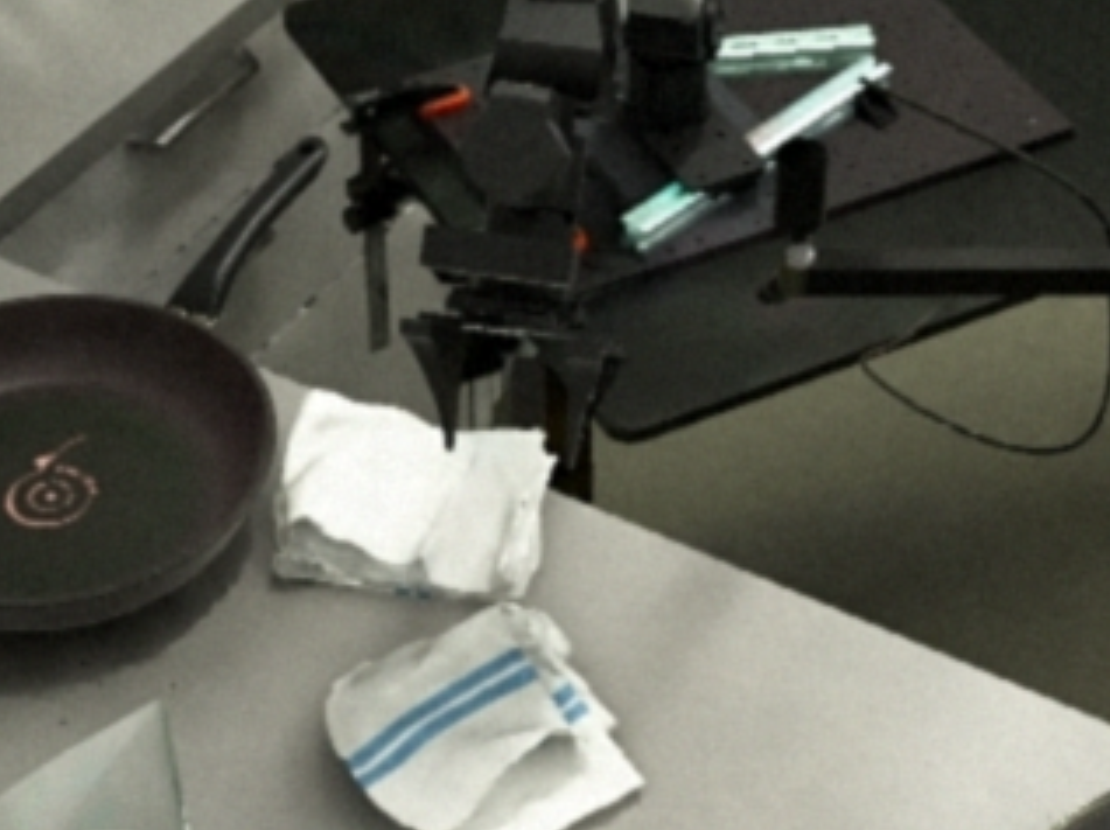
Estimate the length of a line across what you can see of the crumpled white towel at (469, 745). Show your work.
Physical size ≈ 15.5 cm
Edges: (378, 805), (576, 676)
Apparent size = sqrt((576 - 378)^2 + (805 - 676)^2) = 236 px
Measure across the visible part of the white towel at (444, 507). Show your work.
Physical size ≈ 18.4 cm
Edges: (276, 479), (538, 523)
Apparent size = sqrt((538 - 276)^2 + (523 - 479)^2) = 266 px
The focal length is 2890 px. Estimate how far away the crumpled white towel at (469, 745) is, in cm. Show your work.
Distance = focal length * physical size / apparent size = 2890 * 15.5 / 236 = 189.8 cm
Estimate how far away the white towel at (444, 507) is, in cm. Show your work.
Distance = focal length * physical size / apparent size = 2890 * 18.4 / 266 = 199.9 cm
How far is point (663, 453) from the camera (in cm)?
343.0
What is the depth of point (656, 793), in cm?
184.6
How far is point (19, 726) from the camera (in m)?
1.86
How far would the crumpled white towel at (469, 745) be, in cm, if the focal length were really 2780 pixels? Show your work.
Distance = focal length * physical size / apparent size = 2780 * 15.5 / 236 = 182.6 cm
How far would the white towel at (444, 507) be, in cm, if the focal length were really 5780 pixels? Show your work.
Distance = focal length * physical size / apparent size = 5780 * 18.4 / 266 = 399.8 cm
